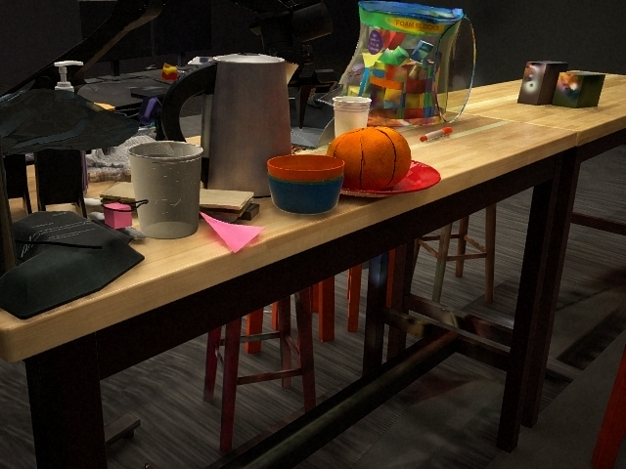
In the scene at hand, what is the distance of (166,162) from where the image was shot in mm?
869

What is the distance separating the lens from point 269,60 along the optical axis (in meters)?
1.09

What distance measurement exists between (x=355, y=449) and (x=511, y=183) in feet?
3.16

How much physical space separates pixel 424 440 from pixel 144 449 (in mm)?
848

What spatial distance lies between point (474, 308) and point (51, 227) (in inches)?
92.74

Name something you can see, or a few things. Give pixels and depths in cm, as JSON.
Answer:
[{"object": "black pouch", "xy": [68, 241], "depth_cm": 81.6}, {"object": "dark brown box", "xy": [540, 93], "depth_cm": 215.4}, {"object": "orange toy pumpkin", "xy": [358, 149], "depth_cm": 112.8}, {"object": "container", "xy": [174, 162], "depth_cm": 87.2}]

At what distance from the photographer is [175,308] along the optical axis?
871 millimetres

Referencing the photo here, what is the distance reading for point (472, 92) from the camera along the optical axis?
2.42 meters

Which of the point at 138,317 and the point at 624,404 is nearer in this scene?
the point at 138,317

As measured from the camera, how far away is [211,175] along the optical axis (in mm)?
1136

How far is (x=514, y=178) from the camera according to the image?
62.20 inches

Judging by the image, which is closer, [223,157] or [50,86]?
[223,157]

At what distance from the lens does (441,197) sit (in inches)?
51.17

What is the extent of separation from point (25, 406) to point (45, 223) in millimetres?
1525

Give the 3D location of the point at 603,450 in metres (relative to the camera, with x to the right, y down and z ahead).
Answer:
(0.841, 0.628, 1.984)

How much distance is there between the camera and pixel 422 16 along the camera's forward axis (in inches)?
63.64

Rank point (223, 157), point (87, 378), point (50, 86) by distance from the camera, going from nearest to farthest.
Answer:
point (87, 378), point (223, 157), point (50, 86)

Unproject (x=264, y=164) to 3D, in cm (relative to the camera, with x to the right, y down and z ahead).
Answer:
(-7.9, -11.4, 111.1)
